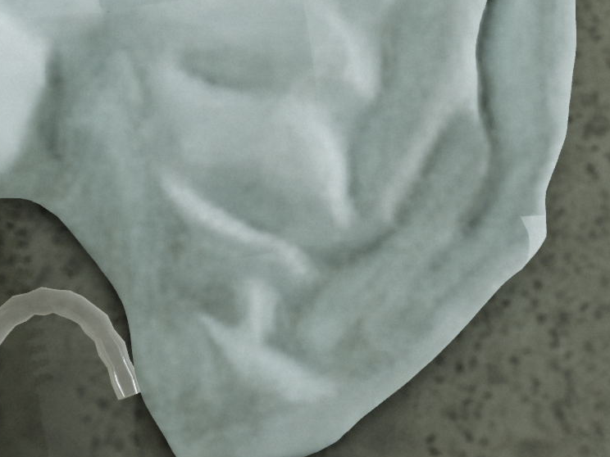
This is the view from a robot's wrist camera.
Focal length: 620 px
How far is it from pixel <348, 397> over to pixel <476, 6>? Answer in metres. A rough figure will do. Answer in a sentence. -> Between pixel <348, 397> and pixel <476, 6>, the distance is 0.11 m.
I want to know how far pixel <442, 378> is from the camera. Answer in metres. A rough figure will do. Answer in a sentence. -> Pixel <442, 378> has a depth from the camera of 0.20 m.
How much distance separates the camera from pixel <348, 397>? Answer in metres. A rough figure will do. Answer in a sentence. -> The distance between the lens and pixel <348, 397> is 0.18 m.
What's the range from the camera to pixel <136, 438>? Answer in metres. A rough figure will do. Answer in a sentence. -> Pixel <136, 438> has a depth from the camera of 0.19 m.
Guess how far pixel <536, 83> is from the lens. Answer in metres. A rough figure will do. Answer in a sentence. -> Seen from the camera, pixel <536, 83> lies at a depth of 0.18 m.
